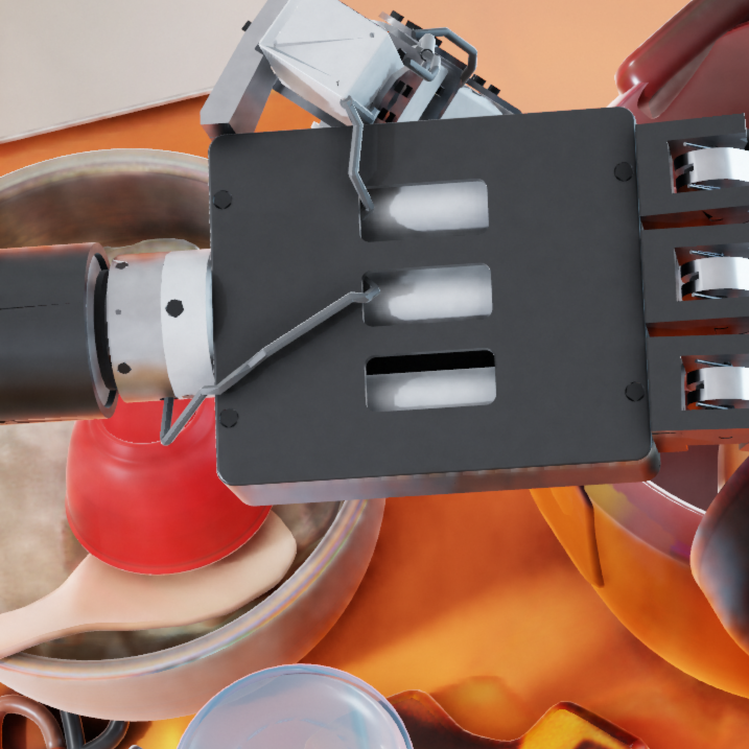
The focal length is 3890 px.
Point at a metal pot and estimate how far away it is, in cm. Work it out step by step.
Pixel: (344, 543)
Endpoints: (52, 707), (369, 561)
Size in pixels = √((369 - 52)² + (707 - 561)²) = 349 px
True size ≈ 14.8 cm
Distance = focal length × true size / size in pixels = 3890 × 14.8 / 349 = 165.0 cm
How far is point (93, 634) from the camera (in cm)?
162.6
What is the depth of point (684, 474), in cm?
169.2
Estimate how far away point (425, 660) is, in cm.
170.6
